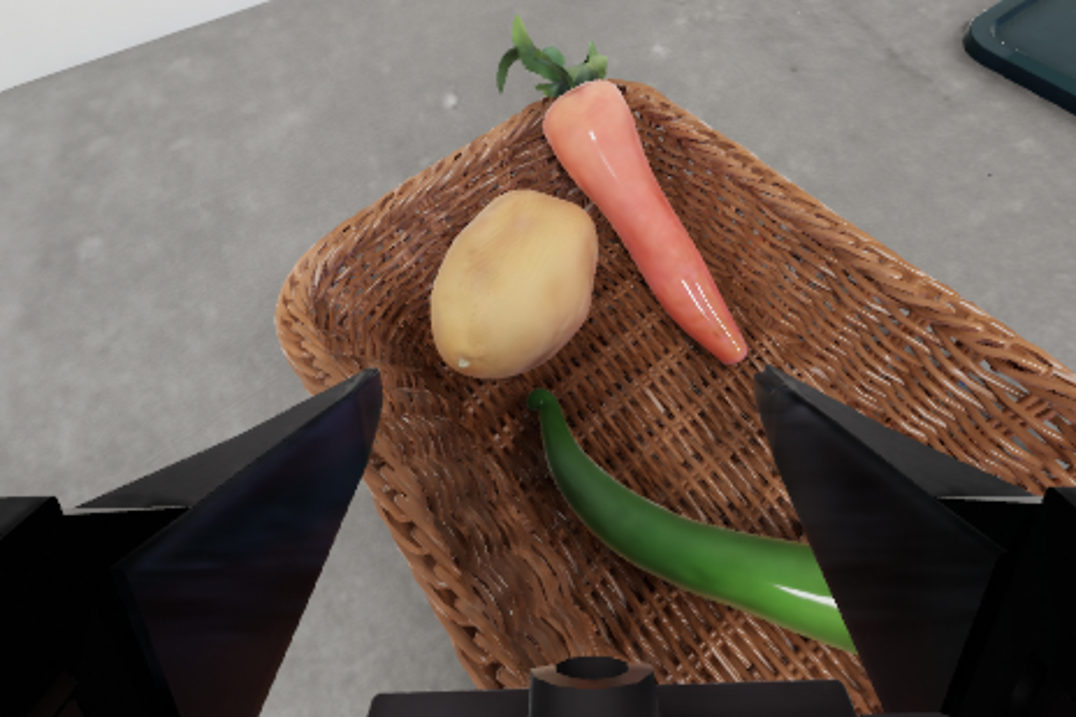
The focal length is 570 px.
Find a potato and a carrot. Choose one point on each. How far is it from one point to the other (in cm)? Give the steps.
Potato: pixel (541, 251), depth: about 22.2 cm
Carrot: pixel (608, 168), depth: about 24.1 cm
Gap in the image plane: about 4.5 cm
Depth gap = 24.1 - 22.2 = 1.9 cm
Straight-line distance = sqrt(gap in the image plane^2 + depth gap^2) = sqrt(4.5^2 + 1.9^2) = 4.9 cm
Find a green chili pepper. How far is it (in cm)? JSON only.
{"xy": [664, 541], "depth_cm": 18.6}
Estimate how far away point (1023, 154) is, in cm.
30.0
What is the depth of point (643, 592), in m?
0.205
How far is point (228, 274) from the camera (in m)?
0.322
